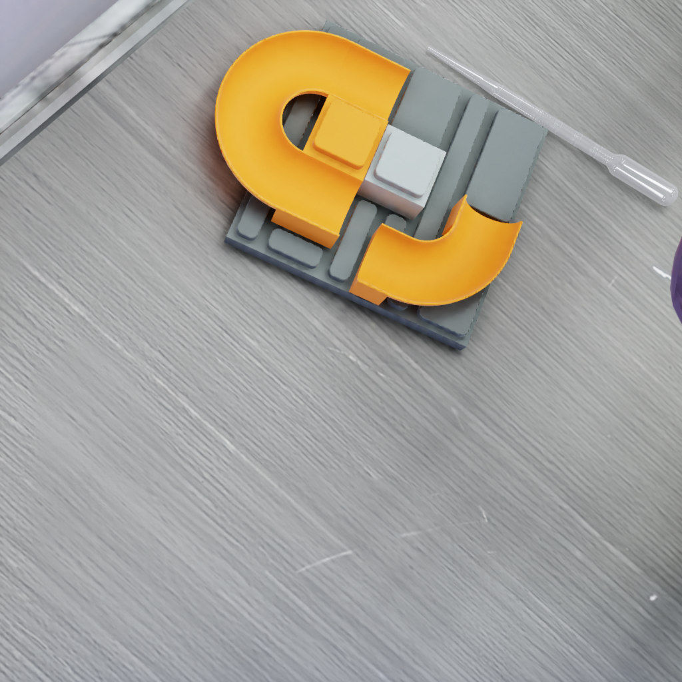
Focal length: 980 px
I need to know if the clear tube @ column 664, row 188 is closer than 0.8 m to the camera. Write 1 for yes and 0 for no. 1
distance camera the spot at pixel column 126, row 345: Around 0.453 m.
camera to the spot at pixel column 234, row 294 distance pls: Around 0.469 m.
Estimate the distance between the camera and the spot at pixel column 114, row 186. Around 0.467 m.
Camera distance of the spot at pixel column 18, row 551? Around 0.426 m.
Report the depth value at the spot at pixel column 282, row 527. Around 0.451 m.
